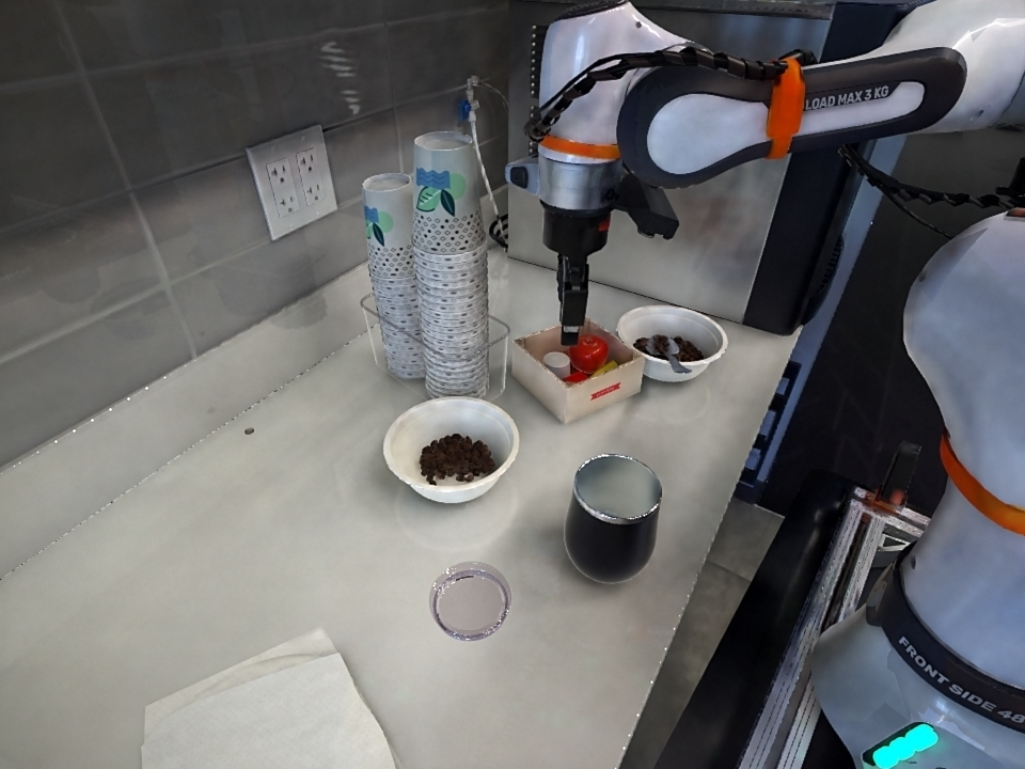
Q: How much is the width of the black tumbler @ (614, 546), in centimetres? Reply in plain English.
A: The breadth of the black tumbler @ (614, 546) is about 8.3 cm.
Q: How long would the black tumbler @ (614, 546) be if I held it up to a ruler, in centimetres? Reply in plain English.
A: The length of the black tumbler @ (614, 546) is about 12.1 cm.
